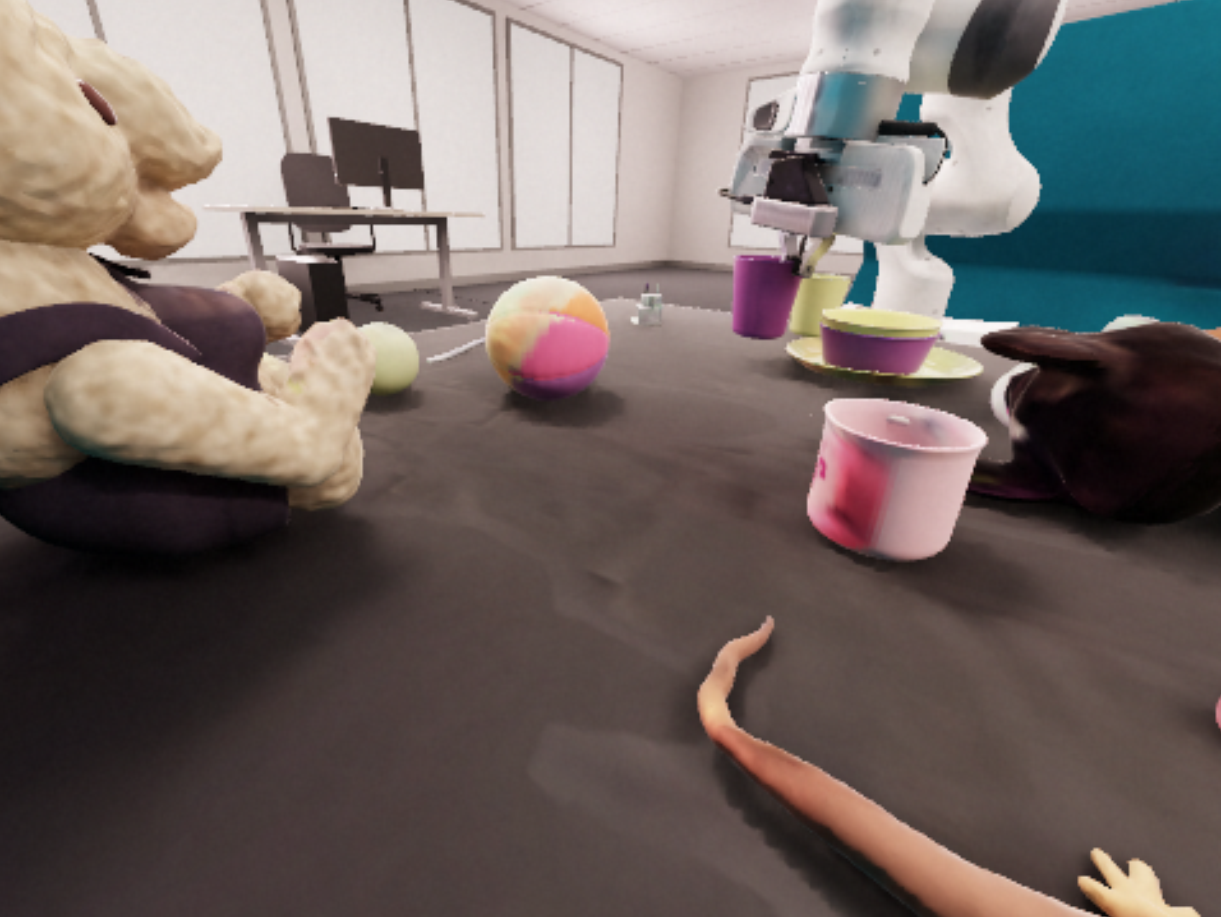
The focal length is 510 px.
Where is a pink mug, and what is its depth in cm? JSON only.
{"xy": [869, 486], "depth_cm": 24.0}
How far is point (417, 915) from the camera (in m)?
0.121
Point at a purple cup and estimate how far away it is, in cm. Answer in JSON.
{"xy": [759, 318], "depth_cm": 55.2}
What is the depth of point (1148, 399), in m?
0.246
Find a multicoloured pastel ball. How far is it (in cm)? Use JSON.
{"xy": [570, 351], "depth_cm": 41.3}
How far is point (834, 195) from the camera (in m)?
0.464
